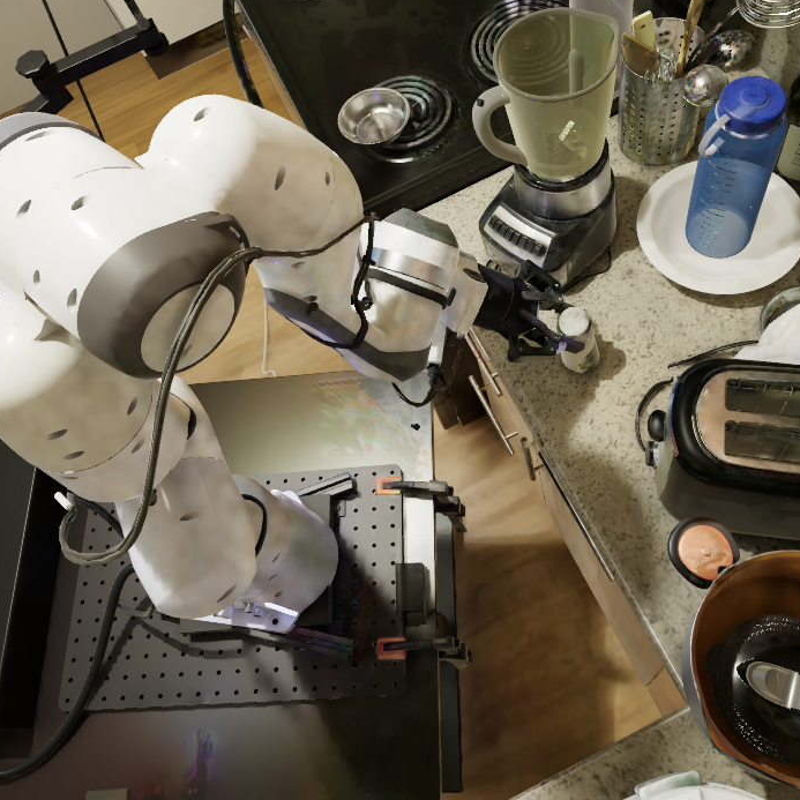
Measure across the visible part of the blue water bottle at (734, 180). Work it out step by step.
Physical size ≈ 9.0 cm
Endpoints: (696, 170), (766, 190)
Size in pixels = √((766 − 696)² + (190 − 170)²) = 73 px
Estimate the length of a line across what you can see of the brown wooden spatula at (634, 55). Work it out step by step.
Physical size ≈ 5.5 cm
Endpoints: (622, 47), (657, 69)
Size in pixels = √((657 − 622)² + (69 − 47)²) = 41 px
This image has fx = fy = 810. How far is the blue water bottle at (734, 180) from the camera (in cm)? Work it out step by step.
Distance from the camera = focal length × physical size / size in pixels = 810 × 9.0 / 73 = 99.9 cm
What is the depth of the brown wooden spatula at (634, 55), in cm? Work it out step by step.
Distance from the camera = focal length × physical size / size in pixels = 810 × 5.5 / 41 = 108.7 cm
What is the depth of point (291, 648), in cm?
105.9
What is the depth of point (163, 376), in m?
0.454
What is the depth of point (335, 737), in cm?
101.7
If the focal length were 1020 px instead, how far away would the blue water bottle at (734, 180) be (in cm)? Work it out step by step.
Distance from the camera = focal length × physical size / size in pixels = 1020 × 9.0 / 73 = 125.8 cm
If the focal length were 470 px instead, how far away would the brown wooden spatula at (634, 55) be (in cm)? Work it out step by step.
Distance from the camera = focal length × physical size / size in pixels = 470 × 5.5 / 41 = 63.0 cm
